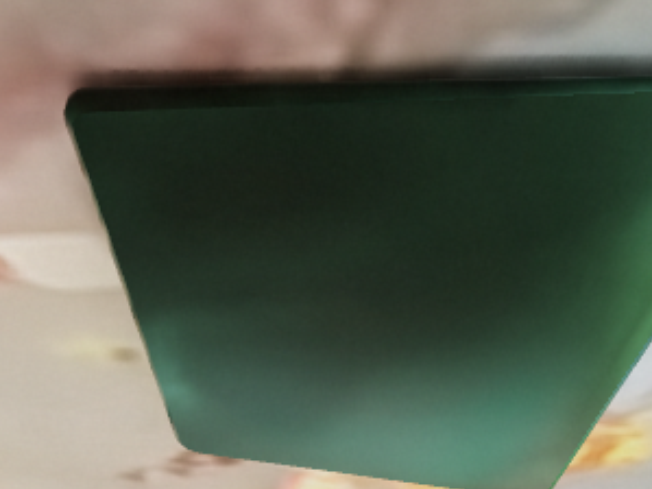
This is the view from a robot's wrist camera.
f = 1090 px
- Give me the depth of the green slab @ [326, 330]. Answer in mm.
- 124 mm
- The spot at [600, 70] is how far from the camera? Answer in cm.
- 9.7 cm
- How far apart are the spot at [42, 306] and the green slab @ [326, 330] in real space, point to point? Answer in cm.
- 3.3 cm
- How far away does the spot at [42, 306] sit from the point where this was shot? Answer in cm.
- 12.4 cm
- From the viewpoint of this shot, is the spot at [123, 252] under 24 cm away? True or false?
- true
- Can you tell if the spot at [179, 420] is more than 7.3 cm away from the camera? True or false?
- true
